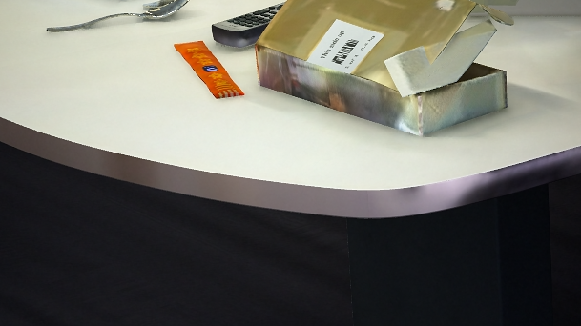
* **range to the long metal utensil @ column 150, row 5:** 11 ft
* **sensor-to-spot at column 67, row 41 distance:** 11 ft
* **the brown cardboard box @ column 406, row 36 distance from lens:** 10 ft
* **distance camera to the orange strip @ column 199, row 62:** 10 ft
